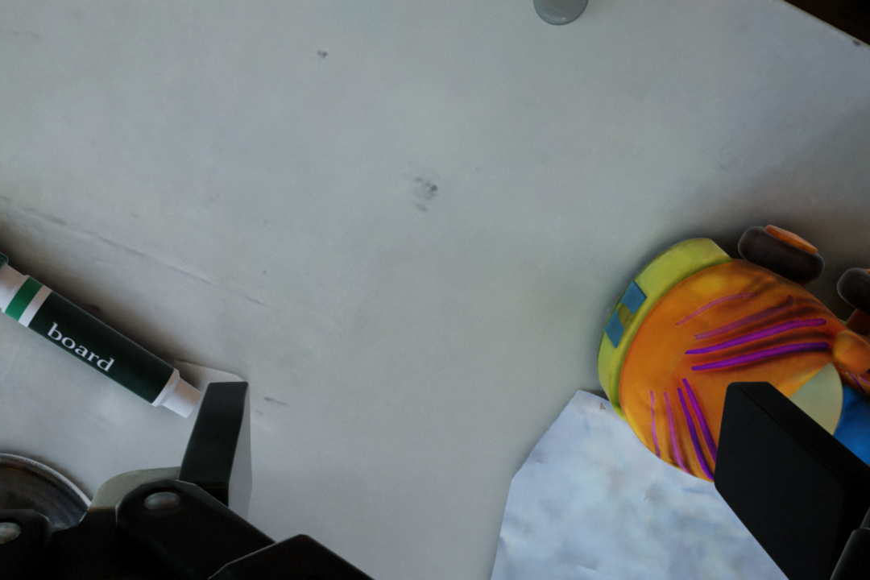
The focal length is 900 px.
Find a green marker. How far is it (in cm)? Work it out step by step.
Position in the image: (105, 354)
Endpoints: (82, 361), (105, 324)
Size in pixels = √((105 − 82)² + (361 − 324)²) = 44 px
Real size ≈ 1.7 cm
Distance = focal length × real size / size in pixels = 900 × 1.7 / 44 = 34.8 cm
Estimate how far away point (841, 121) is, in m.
0.33
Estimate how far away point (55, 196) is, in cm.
34.1
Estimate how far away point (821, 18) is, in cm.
133.7
